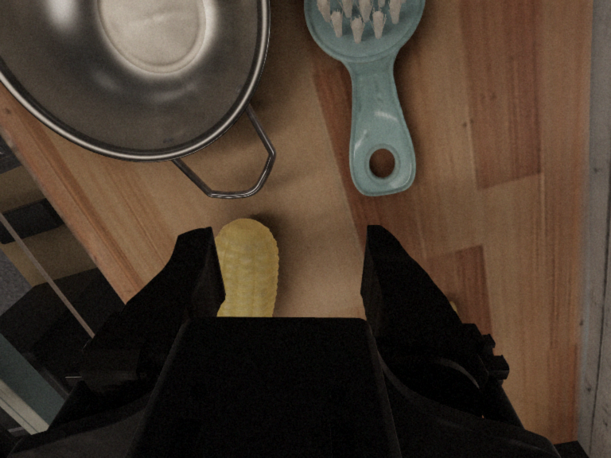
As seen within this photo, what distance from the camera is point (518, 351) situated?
22.1 cm

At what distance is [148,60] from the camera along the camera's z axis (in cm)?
14.6

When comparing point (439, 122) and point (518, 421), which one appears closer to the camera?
point (518, 421)

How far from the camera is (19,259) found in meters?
0.802

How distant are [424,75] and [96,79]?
0.440 feet

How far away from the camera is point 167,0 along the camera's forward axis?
5.36 inches

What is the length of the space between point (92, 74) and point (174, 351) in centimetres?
14.2

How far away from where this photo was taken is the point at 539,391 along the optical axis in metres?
0.237

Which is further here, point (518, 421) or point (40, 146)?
point (40, 146)

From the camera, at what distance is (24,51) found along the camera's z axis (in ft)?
0.418

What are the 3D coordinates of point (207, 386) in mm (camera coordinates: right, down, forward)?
(-11, 18, 41)

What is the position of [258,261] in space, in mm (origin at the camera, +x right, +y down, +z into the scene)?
(-20, 14, 156)

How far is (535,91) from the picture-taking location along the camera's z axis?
0.151 metres

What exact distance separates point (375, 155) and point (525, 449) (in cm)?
12.5

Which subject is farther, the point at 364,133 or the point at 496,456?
the point at 364,133

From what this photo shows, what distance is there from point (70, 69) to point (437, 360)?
16.2 cm

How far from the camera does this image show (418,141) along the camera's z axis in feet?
0.530

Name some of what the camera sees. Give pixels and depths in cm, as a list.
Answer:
- light blue brush [381,39]: 12.5 cm
